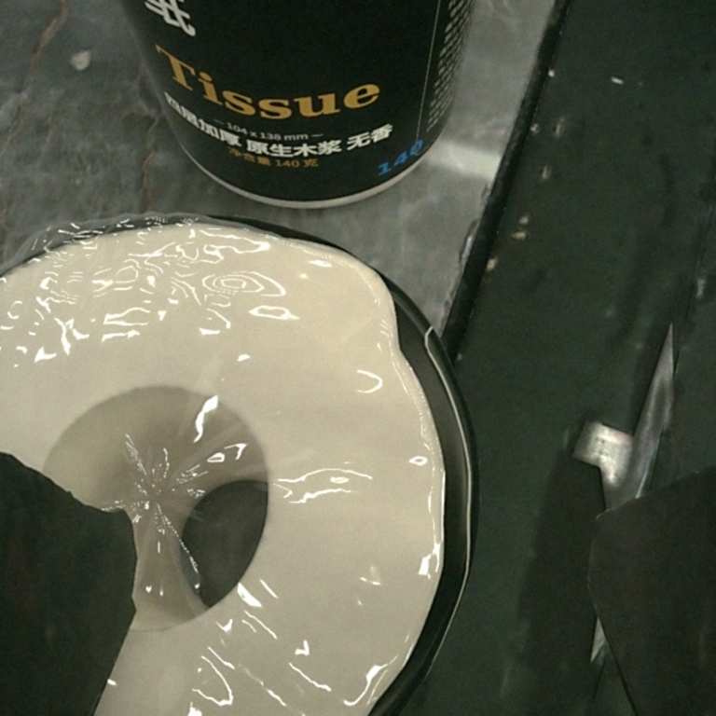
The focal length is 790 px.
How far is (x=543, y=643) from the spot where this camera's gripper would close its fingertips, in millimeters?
143

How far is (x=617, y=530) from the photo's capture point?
9.3cm

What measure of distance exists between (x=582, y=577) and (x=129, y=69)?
22.4 cm

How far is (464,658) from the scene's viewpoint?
0.713 feet

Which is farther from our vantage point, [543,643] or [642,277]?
[642,277]

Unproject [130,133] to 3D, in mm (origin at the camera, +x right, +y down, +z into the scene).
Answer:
(-78, -76, 268)

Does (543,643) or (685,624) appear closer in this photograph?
(685,624)

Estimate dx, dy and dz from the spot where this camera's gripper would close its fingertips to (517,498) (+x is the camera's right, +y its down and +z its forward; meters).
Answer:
(0.046, 0.023, 0.130)

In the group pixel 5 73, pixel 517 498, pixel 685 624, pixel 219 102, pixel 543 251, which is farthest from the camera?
pixel 5 73

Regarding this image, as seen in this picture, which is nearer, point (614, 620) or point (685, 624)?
point (685, 624)

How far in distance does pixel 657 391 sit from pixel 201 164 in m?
0.159

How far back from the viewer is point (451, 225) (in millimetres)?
257

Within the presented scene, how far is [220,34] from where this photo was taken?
0.587ft

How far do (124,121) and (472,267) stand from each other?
5.06 inches

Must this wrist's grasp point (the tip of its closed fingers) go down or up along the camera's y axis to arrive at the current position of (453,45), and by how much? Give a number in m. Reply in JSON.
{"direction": "up", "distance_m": 0.103}

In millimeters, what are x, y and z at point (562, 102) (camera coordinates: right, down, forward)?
(70, -87, 269)

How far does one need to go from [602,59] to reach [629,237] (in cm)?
6.8

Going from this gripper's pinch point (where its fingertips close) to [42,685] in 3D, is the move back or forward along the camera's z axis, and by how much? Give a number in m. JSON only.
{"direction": "back", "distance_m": 0.026}

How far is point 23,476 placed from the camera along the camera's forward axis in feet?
0.221

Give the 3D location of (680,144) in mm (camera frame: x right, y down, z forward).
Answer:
(108, -72, 264)

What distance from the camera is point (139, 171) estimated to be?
26.4 centimetres

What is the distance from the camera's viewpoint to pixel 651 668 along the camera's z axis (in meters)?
0.084

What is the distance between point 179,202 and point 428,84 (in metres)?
0.093

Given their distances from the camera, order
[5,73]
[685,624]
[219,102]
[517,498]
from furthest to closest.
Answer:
[5,73]
[517,498]
[219,102]
[685,624]

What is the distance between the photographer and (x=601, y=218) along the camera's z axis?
25.6 centimetres

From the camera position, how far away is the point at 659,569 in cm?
8.0

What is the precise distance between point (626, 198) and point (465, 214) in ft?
0.174
